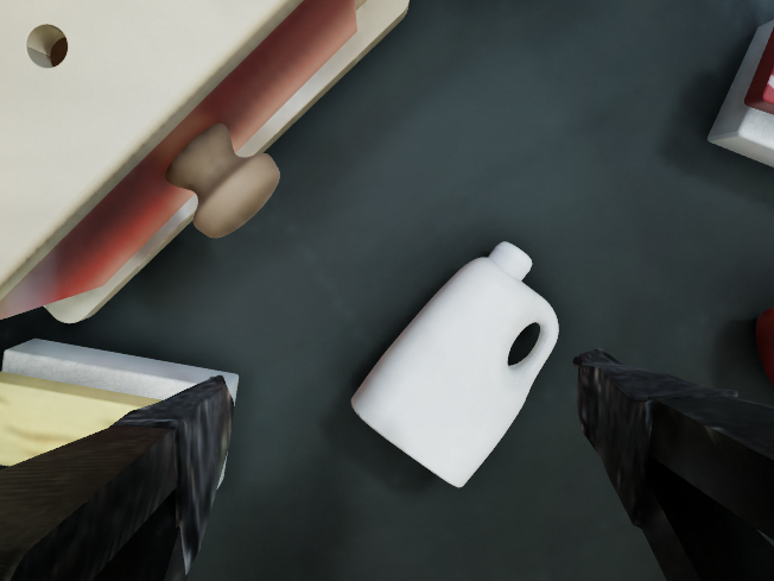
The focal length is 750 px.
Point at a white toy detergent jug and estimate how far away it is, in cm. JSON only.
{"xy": [456, 360], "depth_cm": 21.5}
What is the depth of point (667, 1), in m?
0.226
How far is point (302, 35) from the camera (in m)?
0.174
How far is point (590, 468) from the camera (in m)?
0.241
